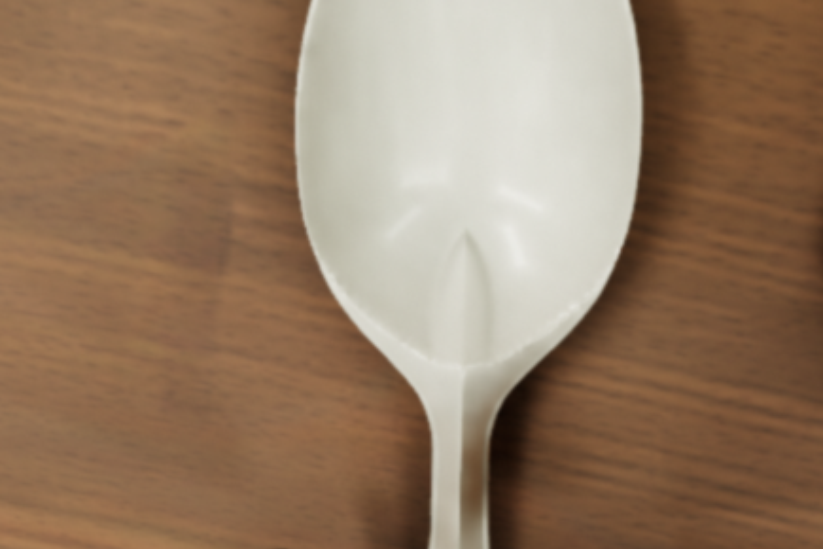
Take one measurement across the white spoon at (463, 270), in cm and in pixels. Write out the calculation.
True span ≈ 3.3 cm
Edges: (321, 270), (611, 270)
Apparent span = 611 − 321 = 290 px
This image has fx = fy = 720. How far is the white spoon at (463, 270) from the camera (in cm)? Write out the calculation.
Depth = focal length × true span ÷ apparent span = 720 × 3.3 ÷ 290 = 8.2 cm
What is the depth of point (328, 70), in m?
0.074
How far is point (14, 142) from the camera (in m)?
0.091
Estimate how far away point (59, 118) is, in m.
0.089
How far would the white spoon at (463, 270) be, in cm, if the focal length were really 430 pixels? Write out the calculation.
Depth = focal length × true span ÷ apparent span = 430 × 3.3 ÷ 290 = 4.9 cm
